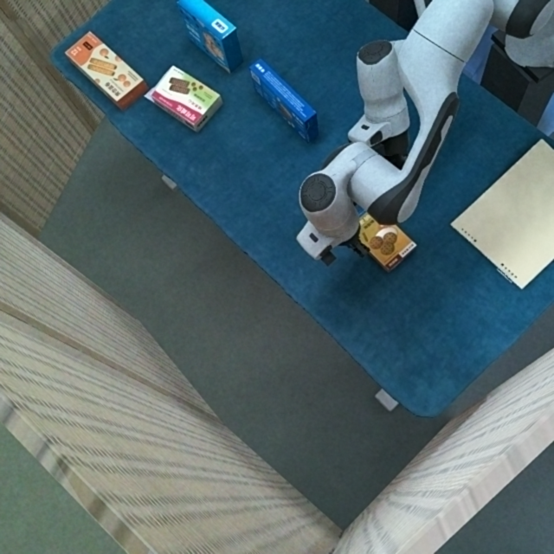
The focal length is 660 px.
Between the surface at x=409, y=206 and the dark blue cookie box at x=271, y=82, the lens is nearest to the surface at x=409, y=206.
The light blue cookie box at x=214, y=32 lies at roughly 1.61 metres from the camera.
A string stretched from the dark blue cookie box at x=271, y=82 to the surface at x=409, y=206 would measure 0.59 metres.
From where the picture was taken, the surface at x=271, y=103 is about 1.66 metres away.
